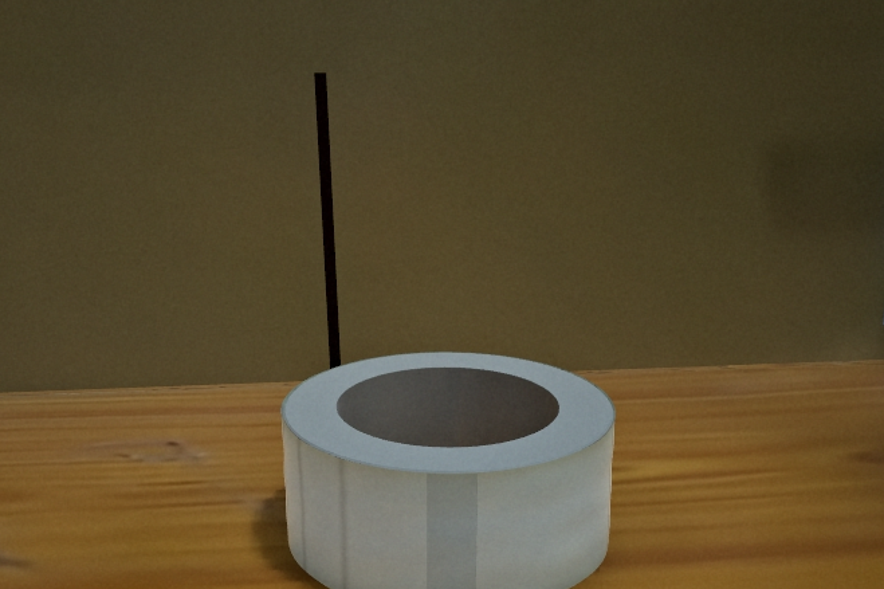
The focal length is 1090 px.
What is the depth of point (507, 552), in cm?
33.2
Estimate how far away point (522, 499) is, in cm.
32.8
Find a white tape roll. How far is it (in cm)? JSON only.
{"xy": [474, 513], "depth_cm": 32.5}
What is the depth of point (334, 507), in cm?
34.0
